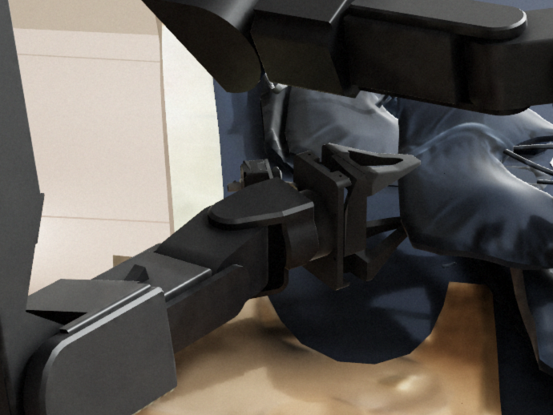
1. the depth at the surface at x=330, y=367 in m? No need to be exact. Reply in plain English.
The camera is 2.0 metres from the surface at x=330, y=367.
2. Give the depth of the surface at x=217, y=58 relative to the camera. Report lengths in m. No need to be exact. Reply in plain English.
The camera is 2.1 metres from the surface at x=217, y=58.
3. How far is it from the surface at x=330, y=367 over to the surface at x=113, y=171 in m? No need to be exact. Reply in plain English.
Straight line: 2.0 metres.
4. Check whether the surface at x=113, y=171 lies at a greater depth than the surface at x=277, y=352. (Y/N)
Y
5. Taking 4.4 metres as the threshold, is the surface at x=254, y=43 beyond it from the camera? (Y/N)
N
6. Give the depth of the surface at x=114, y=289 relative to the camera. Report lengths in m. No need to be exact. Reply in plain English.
I'd say 1.8 metres.
